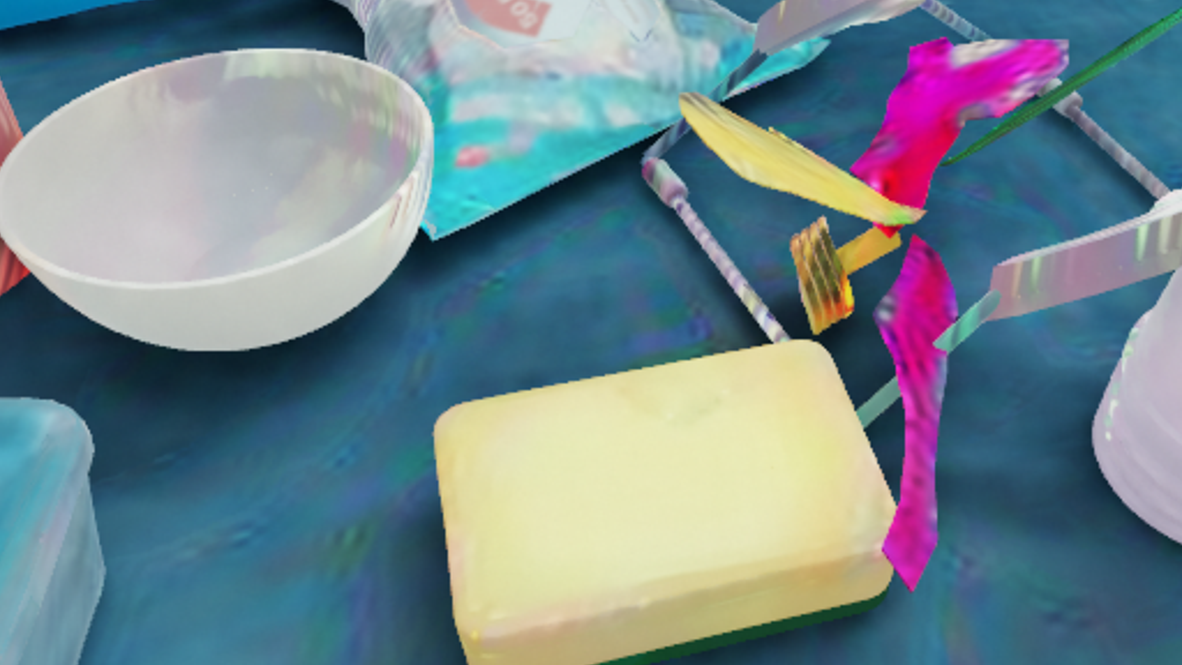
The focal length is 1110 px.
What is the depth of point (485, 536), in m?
0.269
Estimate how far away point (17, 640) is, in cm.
22.6
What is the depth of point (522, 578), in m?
0.261
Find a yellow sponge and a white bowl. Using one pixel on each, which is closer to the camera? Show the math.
Yellow sponge: pixel (557, 506), depth ≈ 27.6 cm
White bowl: pixel (319, 148), depth ≈ 39.1 cm
Comparison: 27.6 < 39.1
Closer: yellow sponge
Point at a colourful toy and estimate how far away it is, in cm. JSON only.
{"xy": [919, 98], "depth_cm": 38.4}
